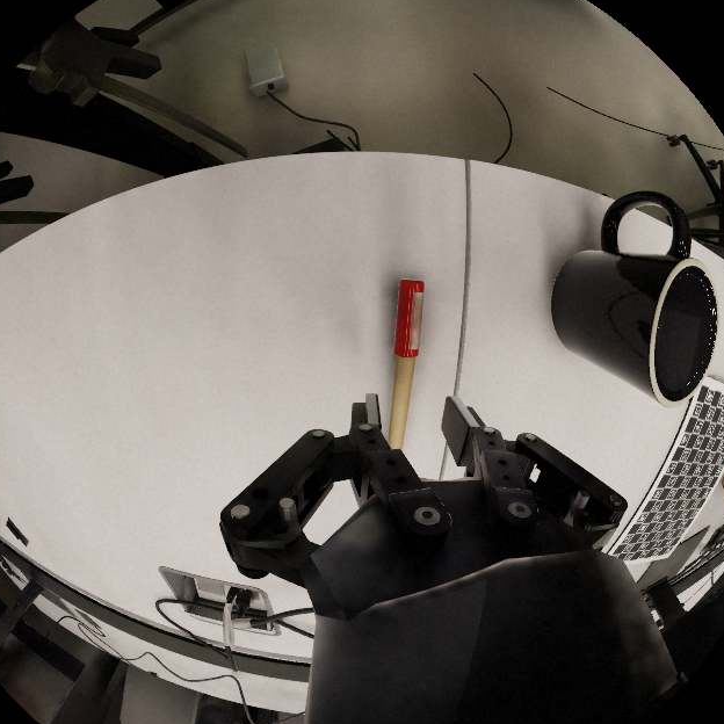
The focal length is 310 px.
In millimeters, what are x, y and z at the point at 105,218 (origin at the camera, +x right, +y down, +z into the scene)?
(-201, -120, 172)

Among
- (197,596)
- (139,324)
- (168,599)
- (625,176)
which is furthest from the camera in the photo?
(625,176)

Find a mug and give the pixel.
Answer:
[622, 312]

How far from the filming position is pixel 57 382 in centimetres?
21.3

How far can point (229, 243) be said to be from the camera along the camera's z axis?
0.605ft

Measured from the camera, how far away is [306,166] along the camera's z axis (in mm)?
171

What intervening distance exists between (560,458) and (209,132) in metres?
0.46

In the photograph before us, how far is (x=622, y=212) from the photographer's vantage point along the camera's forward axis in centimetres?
14.6

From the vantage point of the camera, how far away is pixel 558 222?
0.585ft

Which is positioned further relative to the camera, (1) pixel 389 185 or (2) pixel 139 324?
(2) pixel 139 324

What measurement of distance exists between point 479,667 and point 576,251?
245mm

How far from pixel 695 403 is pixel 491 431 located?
0.35m

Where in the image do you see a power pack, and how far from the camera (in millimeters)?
(258, 63), 616 millimeters

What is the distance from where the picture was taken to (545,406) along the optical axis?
8.63 inches

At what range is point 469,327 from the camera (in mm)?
202

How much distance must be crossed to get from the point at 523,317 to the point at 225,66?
1.23 metres

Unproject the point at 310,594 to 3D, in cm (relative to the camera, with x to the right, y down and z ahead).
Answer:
(-1.1, 5.3, 5.7)

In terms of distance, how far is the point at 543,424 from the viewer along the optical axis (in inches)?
8.81

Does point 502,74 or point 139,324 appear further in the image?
point 502,74
